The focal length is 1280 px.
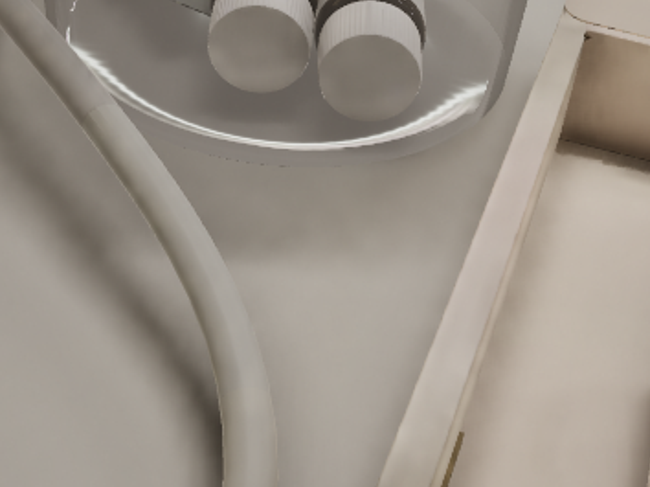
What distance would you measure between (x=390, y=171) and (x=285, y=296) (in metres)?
0.045

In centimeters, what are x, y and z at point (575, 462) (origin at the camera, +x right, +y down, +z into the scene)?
(3.9, 3.4, 19.7)

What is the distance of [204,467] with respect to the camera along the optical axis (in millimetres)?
192

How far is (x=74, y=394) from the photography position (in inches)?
7.94

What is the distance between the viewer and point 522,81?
0.289 metres

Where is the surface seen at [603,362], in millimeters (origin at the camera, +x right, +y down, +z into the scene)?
(47, 20, 215)

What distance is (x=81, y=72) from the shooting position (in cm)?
22.3

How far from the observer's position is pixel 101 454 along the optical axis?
193mm

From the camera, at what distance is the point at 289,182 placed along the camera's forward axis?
25.0cm

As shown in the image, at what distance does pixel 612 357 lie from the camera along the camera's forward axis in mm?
216

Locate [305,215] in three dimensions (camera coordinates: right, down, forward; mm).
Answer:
(-4, -5, 242)

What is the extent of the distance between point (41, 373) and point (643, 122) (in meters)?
0.132

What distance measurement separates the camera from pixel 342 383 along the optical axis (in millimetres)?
208

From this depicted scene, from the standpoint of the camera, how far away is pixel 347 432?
200 millimetres
